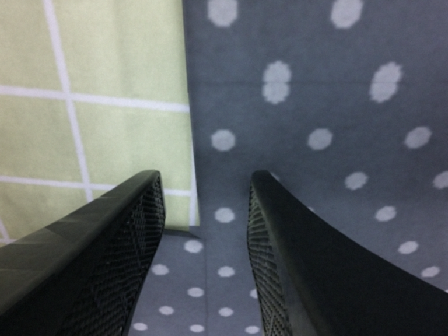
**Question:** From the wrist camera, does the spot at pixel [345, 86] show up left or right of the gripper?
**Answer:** right

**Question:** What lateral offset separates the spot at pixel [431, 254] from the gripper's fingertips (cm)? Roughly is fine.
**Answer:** right 11

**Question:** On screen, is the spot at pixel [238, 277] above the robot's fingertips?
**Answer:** no

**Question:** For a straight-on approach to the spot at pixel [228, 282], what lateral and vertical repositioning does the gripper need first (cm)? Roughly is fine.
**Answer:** right 1, down 6

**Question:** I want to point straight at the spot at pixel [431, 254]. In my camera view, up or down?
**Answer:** down

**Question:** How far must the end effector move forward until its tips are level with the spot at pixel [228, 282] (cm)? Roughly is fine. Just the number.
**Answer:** 1

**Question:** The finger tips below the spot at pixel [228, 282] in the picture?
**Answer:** no

